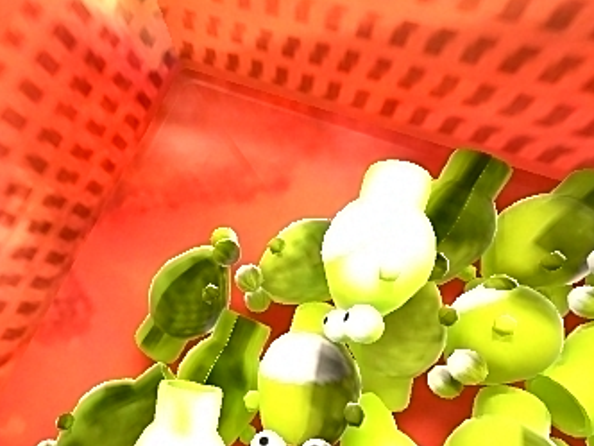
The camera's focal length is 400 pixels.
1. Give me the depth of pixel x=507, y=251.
6.2 inches
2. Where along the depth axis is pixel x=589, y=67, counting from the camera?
5.8 inches
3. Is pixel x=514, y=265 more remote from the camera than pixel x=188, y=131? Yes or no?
no
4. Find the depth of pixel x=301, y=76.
7.2 inches
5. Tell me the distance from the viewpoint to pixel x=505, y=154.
7.3 inches
